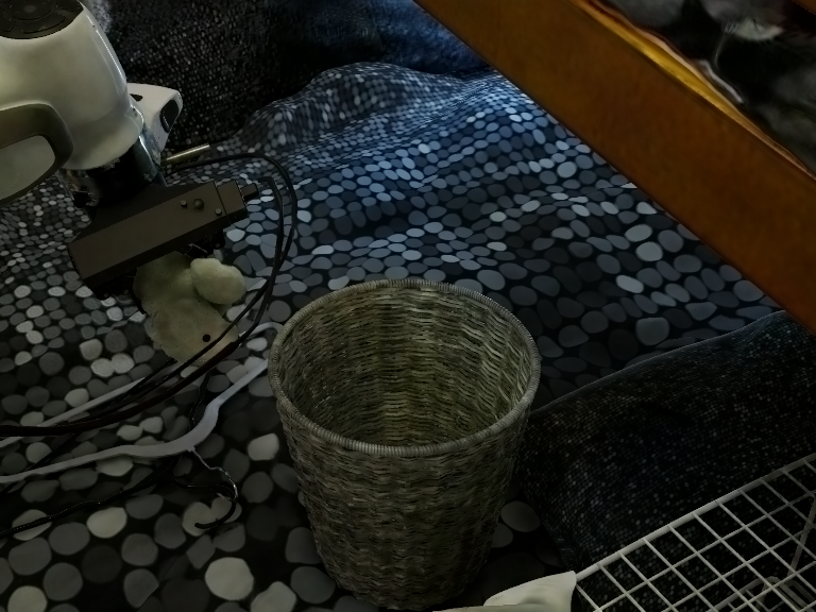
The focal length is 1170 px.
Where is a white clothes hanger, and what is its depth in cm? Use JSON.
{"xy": [136, 451], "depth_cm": 136.6}
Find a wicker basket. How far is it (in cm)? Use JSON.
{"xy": [379, 548], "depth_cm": 118.9}
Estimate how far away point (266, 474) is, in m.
1.369
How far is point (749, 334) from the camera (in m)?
1.509
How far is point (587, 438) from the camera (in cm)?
135.9
